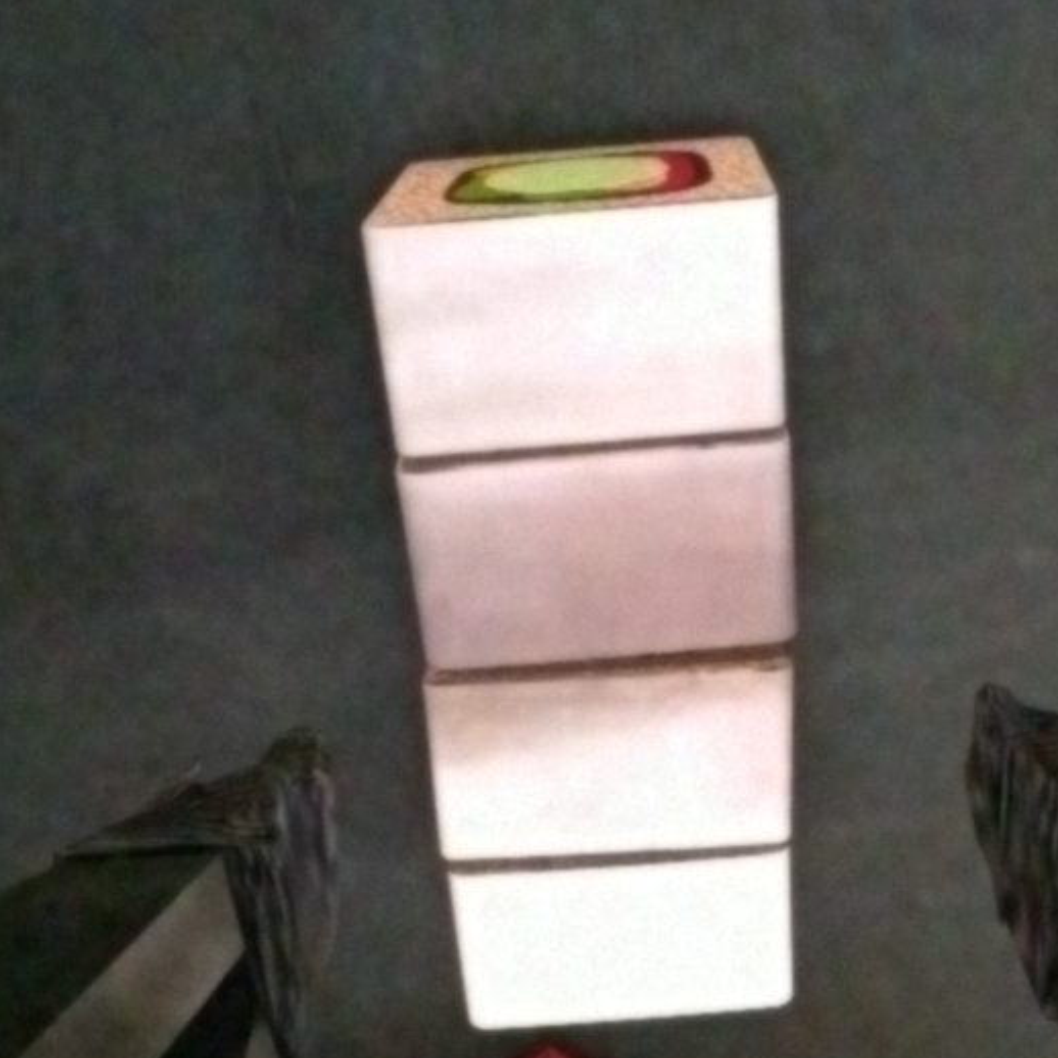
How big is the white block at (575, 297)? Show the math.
Real size ≈ 3.6 cm
Edge pixels: (374, 313), (779, 281)
Apparent size = sqrt((779 - 374)^2 + (313 - 281)^2) = 406 px
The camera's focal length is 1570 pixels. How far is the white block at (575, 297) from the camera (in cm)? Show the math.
Distance from the camera = focal length * real size / apparent size = 1570 * 3.6 / 406 = 13.9 cm
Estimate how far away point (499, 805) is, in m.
0.164
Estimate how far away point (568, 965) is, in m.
0.175
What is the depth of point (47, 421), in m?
0.180
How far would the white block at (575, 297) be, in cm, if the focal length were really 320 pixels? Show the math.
Distance from the camera = focal length * real size / apparent size = 320 * 3.6 / 406 = 2.8 cm
